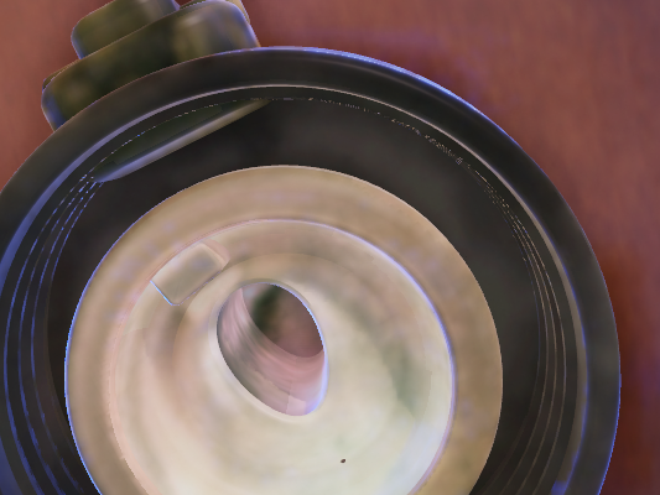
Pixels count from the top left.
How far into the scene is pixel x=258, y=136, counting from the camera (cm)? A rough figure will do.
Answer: 9
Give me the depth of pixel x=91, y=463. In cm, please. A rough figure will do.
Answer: 8
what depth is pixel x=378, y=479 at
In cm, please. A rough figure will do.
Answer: 9
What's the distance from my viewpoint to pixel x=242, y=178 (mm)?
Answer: 76
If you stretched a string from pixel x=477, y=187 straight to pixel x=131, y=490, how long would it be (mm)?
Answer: 47
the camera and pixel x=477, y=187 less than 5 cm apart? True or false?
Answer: False.
